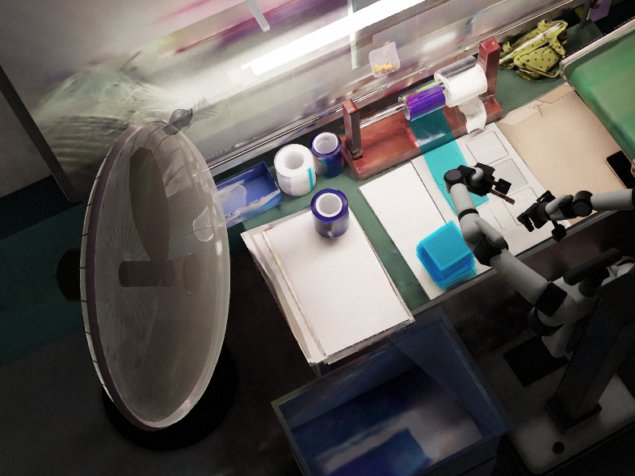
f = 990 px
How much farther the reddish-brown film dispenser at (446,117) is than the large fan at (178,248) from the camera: 2.4 feet.
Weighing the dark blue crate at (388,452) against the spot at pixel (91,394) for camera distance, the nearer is the dark blue crate at (388,452).
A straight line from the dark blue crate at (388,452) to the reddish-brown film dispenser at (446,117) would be 3.9 feet long.
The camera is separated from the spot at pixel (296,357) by 13.1 feet.
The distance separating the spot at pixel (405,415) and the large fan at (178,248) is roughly 3.8 feet.
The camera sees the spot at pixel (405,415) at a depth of 11.5 feet.
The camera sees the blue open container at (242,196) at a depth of 11.1 feet.
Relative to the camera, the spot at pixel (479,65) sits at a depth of 11.1 feet.
